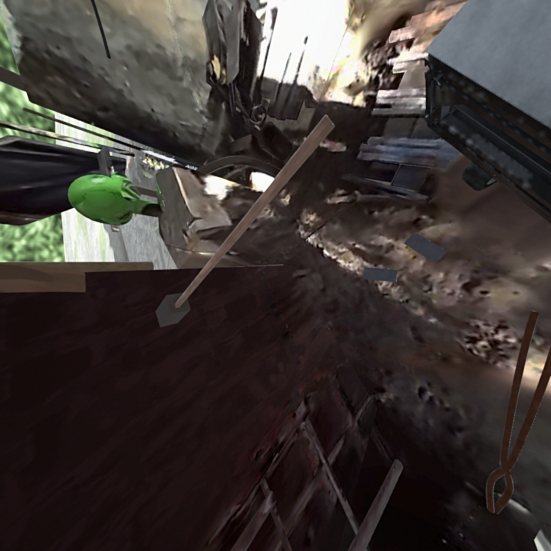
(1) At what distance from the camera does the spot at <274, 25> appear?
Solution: 25.8 inches.
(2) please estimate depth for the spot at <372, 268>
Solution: 22.8 inches.
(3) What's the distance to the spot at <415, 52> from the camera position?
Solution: 18.9 inches.
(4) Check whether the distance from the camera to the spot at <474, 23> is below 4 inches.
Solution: No.
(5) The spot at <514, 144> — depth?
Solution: 8.8 inches.
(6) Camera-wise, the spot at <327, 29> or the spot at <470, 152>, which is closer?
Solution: The spot at <470, 152>.
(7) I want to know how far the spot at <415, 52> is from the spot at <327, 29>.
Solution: 10.6 inches.
